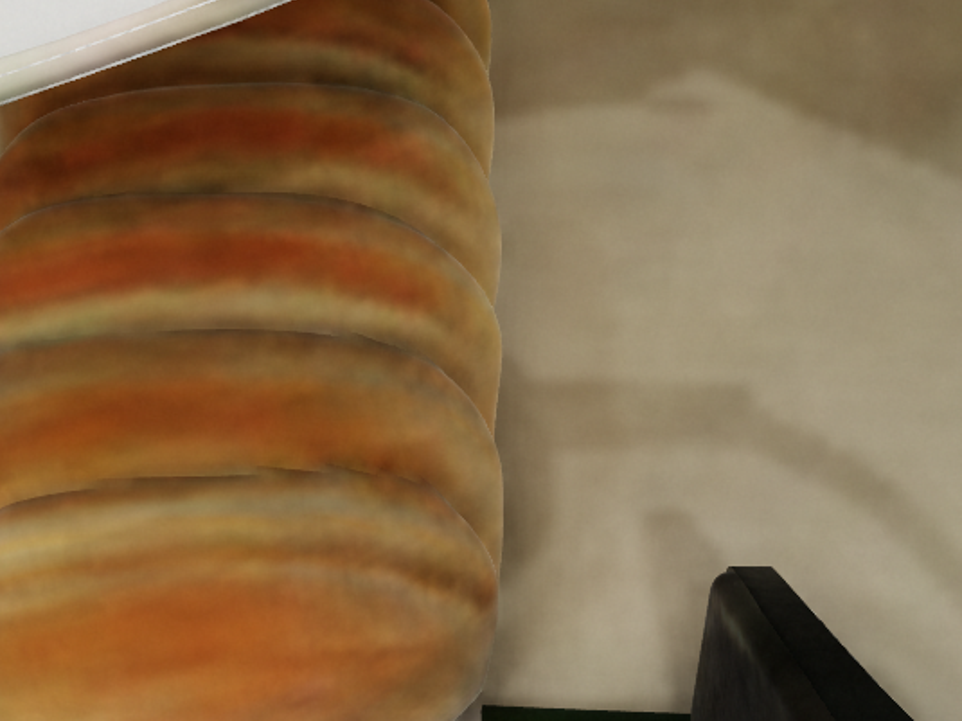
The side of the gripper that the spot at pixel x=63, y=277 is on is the left.
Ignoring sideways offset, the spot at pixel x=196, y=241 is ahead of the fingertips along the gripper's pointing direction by 2cm.
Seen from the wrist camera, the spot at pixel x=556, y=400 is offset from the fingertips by 4cm right.
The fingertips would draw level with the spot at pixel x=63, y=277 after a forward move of 2cm.
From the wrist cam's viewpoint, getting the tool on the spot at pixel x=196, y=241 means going up.
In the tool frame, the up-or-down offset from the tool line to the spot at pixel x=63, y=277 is 3cm up.
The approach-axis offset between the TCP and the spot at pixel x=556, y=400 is 5cm.
